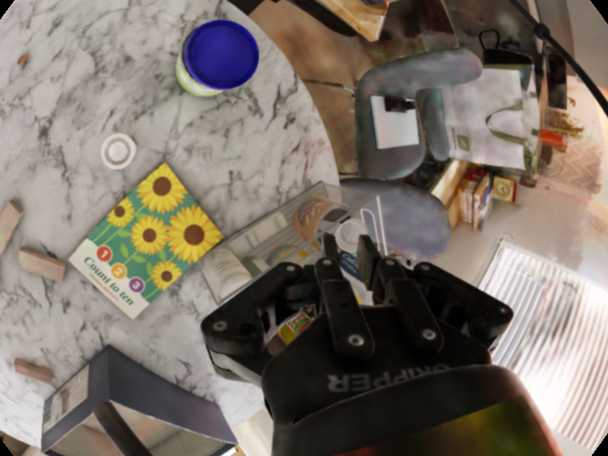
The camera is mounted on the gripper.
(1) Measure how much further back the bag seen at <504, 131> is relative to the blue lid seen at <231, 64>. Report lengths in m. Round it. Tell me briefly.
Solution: Approximately 0.61 m.
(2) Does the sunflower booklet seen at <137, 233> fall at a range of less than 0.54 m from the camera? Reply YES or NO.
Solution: YES.
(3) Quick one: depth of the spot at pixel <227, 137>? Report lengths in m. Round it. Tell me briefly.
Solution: Approximately 0.32 m.
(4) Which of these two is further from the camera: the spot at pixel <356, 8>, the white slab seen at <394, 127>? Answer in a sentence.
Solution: My answer is the white slab seen at <394, 127>.
